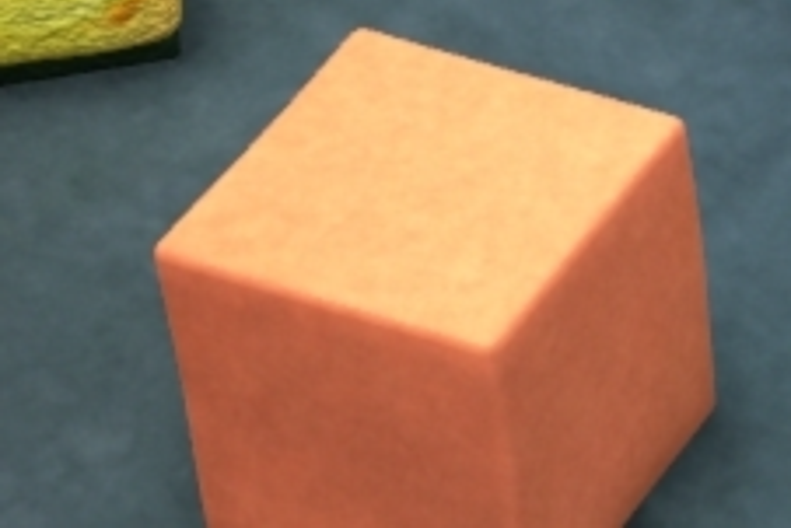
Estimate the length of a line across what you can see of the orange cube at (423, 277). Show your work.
Physical span ≈ 10.1 cm
Opposite edges: (161, 277), (706, 277)
Apparent span = 706 - 161 = 545 px
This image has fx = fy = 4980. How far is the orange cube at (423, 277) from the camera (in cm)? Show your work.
Distance from the camera = focal length × physical span / apparent span = 4980 × 10.1 / 545 = 92.3 cm
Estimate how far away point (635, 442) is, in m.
0.901
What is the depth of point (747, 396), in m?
0.936
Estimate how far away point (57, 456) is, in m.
0.934
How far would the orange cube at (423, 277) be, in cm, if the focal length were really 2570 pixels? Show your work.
Distance from the camera = focal length × physical span / apparent span = 2570 × 10.1 / 545 = 47.6 cm
